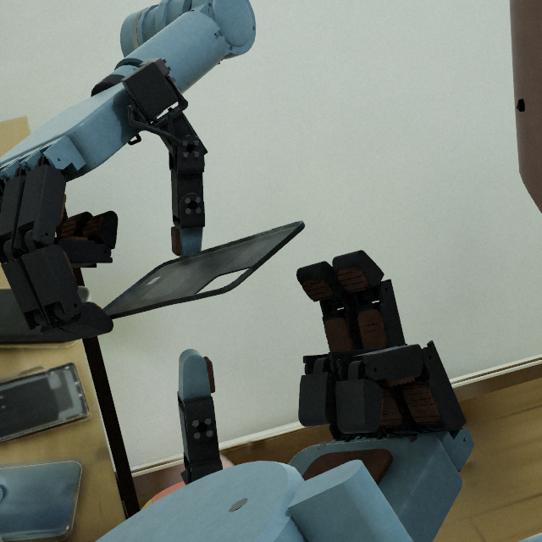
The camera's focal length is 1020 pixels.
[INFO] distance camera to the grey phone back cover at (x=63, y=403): 86.2 centimetres.
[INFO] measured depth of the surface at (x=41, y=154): 65.4 centimetres.
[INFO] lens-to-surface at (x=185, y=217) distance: 67.8 centimetres.
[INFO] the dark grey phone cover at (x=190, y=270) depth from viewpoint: 64.7 centimetres.
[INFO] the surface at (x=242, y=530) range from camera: 18.7 centimetres.
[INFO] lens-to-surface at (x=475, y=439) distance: 182.5 centimetres.
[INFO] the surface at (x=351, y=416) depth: 52.2 centimetres.
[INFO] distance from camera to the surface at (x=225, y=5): 83.4 centimetres.
